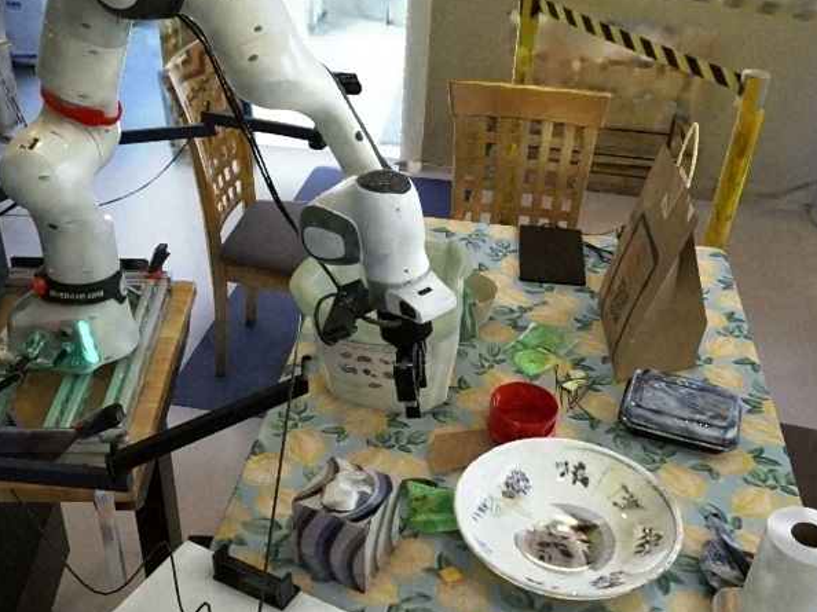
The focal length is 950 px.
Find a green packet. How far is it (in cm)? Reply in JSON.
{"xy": [429, 508], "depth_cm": 143.8}
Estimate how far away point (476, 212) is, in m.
2.633
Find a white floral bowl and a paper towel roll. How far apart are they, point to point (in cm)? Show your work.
White floral bowl: pixel (608, 516), depth ≈ 145.4 cm
Paper towel roll: pixel (780, 583), depth ≈ 105.4 cm
Offset in the image plane ≈ 12.0 cm
Depth offset = 145.4 − 105.4 = 40.0 cm
Total distance = √(offset in the image plane² + depth offset²) = √(12.0² + 40.0²) = 41.8 cm
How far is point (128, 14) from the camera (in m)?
1.149
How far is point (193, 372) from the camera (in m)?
2.966
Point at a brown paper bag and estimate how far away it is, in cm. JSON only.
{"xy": [665, 216], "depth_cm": 167.7}
